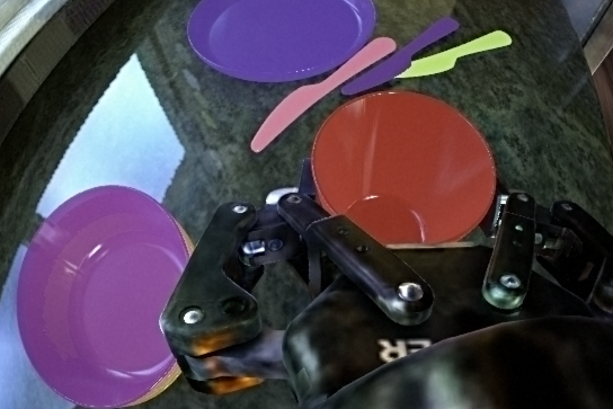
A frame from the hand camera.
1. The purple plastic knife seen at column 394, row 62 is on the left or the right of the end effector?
Right.
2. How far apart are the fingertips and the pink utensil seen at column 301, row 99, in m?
~0.133 m.
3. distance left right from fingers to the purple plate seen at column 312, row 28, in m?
Left by 0.047 m.
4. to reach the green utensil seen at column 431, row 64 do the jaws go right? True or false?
True.
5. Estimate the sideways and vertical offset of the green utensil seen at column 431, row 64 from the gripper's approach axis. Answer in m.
Right by 0.064 m; up by 0.032 m.
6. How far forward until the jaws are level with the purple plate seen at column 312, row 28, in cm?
~20.6 cm.
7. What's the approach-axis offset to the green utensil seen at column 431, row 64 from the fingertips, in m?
~0.169 m.
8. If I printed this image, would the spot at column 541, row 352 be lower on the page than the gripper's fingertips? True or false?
True.
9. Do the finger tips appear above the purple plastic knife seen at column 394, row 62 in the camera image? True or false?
False.
